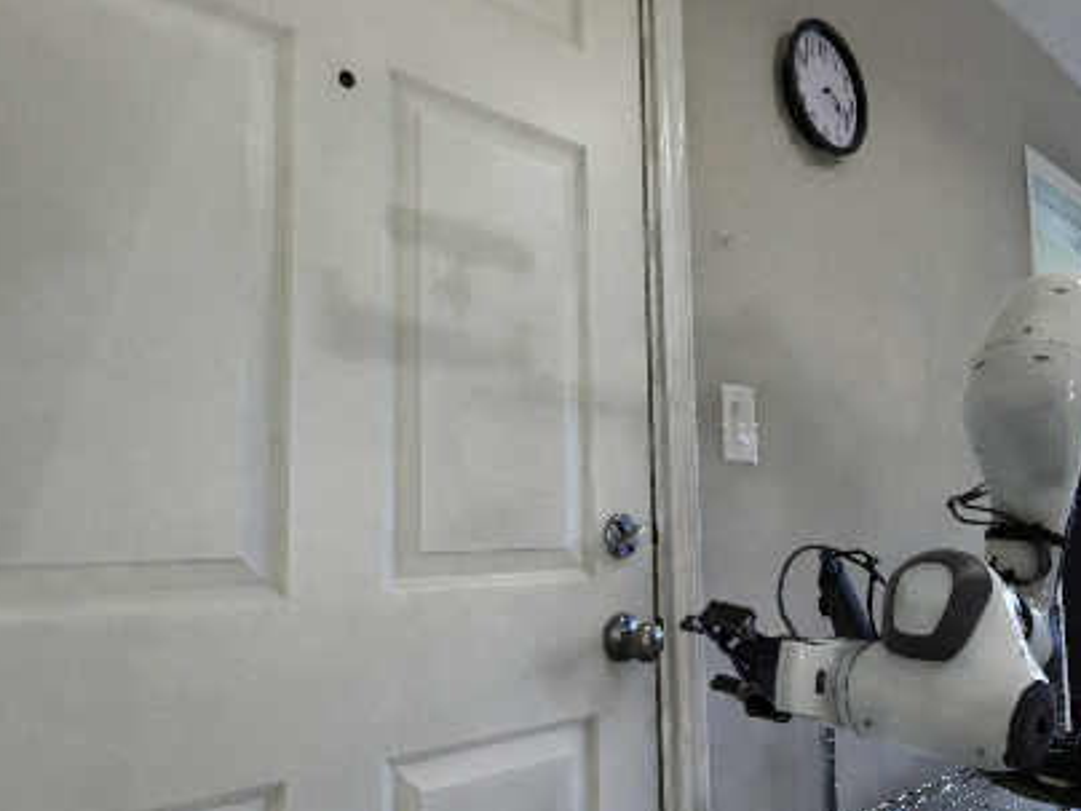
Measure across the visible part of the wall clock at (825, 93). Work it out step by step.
Physical size ≈ 24.2 cm
Opposite edges: (801, 21), (845, 154)
Apparent size = √((845 − 801)² + (154 − 21)²) = 140 px
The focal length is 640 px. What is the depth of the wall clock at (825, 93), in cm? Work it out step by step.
Distance = focal length × physical size ÷ apparent size = 640 × 24.2 ÷ 140 = 110.6 cm
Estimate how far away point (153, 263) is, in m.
0.598
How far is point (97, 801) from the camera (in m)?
0.548
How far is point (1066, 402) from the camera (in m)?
0.577
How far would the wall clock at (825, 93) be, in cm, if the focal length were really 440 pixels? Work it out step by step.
Distance = focal length × physical size ÷ apparent size = 440 × 24.2 ÷ 140 = 76.1 cm
